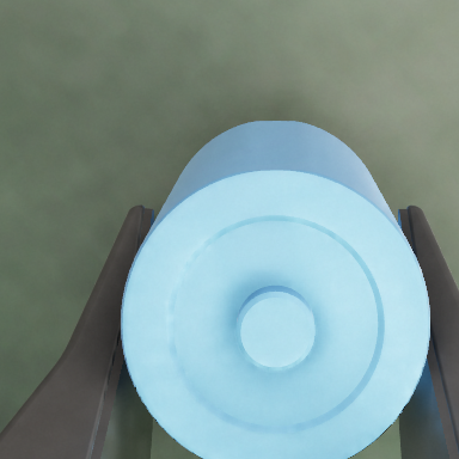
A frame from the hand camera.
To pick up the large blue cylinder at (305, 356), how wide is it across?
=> About 1.3 inches across.
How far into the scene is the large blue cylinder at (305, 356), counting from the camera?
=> It's roughly 5.2 inches from the lens.
